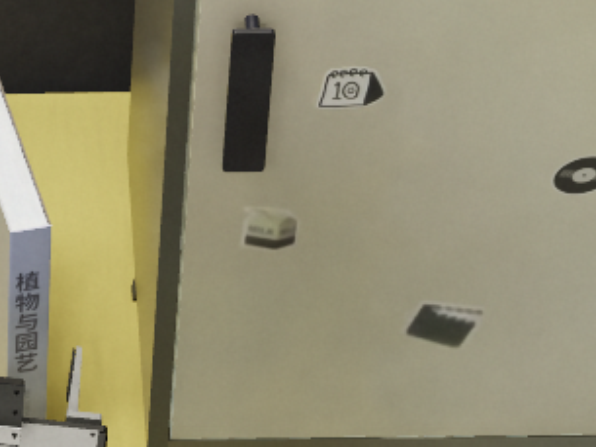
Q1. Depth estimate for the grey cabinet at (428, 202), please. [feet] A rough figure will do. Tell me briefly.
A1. Estimated at 14 feet.

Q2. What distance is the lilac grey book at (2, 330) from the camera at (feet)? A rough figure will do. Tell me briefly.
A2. Looks like 15 feet.

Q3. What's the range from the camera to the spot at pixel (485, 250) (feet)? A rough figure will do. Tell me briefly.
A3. 14 feet, roughly.

